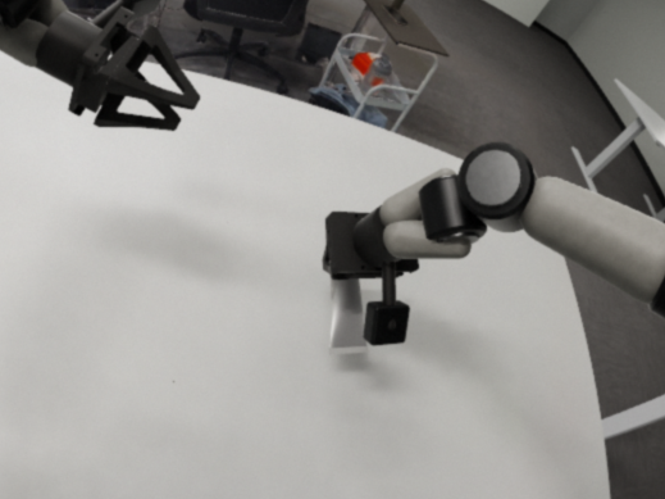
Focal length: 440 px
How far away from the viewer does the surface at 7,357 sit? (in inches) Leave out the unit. 15.8
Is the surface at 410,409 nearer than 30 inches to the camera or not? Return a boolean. true
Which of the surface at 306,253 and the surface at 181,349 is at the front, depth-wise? surface at 181,349
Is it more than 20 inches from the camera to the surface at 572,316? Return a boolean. true
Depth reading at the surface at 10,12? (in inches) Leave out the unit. 9.5
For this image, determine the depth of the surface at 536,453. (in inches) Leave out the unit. 24.3
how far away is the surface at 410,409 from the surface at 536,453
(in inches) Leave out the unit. 10.0
